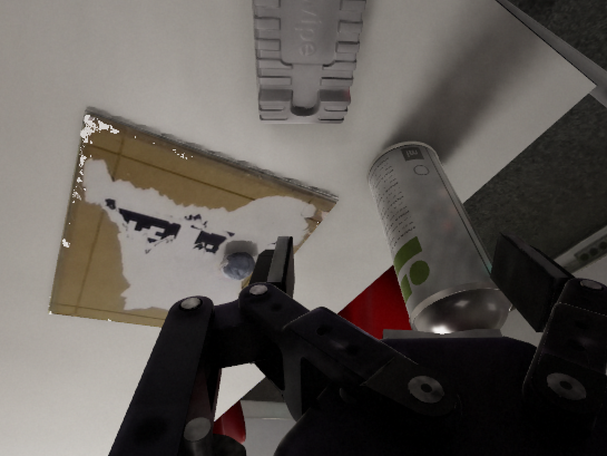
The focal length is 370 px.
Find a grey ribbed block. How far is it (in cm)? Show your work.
Pixel: (297, 57)
Endpoints: (255, 49), (359, 49)
Apparent size = 359 − 255 = 104 px
Physical size ≈ 5.4 cm
Depth = focal length × physical size ÷ apparent size = 370 × 5.4 ÷ 104 = 19.2 cm
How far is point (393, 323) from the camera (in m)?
0.591
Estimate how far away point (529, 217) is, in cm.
161.8
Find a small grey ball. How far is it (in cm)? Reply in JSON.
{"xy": [241, 268], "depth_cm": 36.6}
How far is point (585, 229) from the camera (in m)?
1.735
